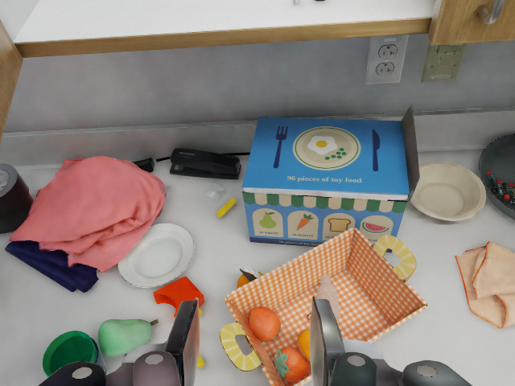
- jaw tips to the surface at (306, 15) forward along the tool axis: 0.339 m
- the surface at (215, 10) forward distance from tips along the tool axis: 0.365 m
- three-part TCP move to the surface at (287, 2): right 0.034 m, up 0.182 m, forward 0.363 m
